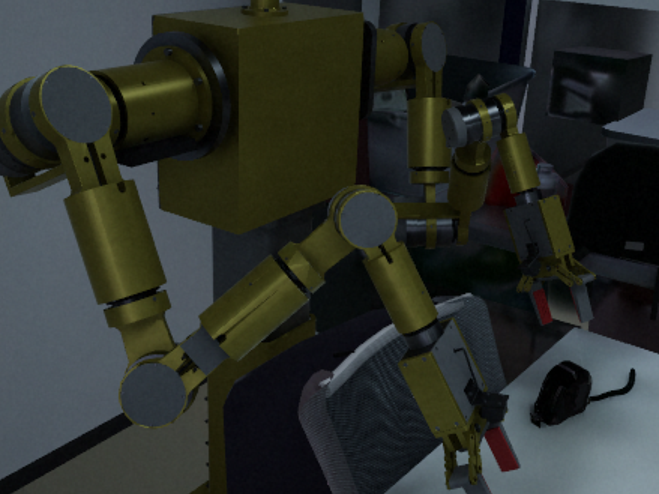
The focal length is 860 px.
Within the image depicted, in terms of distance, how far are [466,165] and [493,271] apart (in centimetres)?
126.4

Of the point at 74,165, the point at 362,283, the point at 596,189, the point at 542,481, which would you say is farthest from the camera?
the point at 362,283

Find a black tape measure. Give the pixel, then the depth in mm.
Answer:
(563, 400), 1296 mm

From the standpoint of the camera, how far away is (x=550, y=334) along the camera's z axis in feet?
7.462

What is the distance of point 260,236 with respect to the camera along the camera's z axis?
4.381 feet

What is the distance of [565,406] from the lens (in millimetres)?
1304

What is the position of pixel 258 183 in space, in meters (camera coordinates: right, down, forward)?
(-0.102, -0.091, 1.248)

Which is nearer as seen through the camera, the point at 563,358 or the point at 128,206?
the point at 128,206

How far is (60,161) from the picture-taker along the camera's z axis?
1015 mm

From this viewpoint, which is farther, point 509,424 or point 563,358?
point 563,358

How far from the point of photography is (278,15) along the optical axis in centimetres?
126.1

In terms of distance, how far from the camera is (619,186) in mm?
1988

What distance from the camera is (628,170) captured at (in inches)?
77.51

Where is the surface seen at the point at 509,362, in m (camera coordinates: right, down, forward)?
(0.501, 0.321, 2.380)

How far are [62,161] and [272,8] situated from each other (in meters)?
0.447

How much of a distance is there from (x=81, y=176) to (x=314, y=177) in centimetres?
47.2

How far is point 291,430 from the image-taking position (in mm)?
1195

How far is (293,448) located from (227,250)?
349 mm
